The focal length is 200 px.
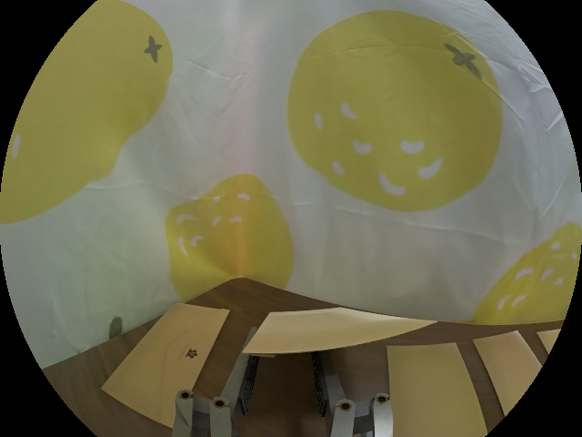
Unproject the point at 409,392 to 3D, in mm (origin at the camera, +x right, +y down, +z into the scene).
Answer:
(123, 180, 126)

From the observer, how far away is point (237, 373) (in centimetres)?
9.0

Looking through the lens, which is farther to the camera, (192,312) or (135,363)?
(192,312)

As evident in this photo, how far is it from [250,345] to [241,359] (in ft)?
0.096

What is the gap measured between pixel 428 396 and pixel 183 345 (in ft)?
0.967

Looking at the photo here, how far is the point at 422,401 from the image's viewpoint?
0.109 m

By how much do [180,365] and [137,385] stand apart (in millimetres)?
63

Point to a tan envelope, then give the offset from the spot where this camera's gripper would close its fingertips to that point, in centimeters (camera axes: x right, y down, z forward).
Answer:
(278, 340), offset (-0.3, -2.8, -4.2)

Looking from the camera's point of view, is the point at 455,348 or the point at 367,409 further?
the point at 455,348

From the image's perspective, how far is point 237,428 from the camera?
60mm

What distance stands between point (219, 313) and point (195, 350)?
0.085 metres

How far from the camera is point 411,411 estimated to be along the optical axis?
0.102 meters

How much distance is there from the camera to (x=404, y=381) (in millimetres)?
143

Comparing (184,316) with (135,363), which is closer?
(135,363)

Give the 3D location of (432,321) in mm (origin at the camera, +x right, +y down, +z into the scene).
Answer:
(81, 59, 85)

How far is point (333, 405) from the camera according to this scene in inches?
2.61

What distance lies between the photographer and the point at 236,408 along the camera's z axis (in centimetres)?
6.6

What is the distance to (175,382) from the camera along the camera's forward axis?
14.0cm
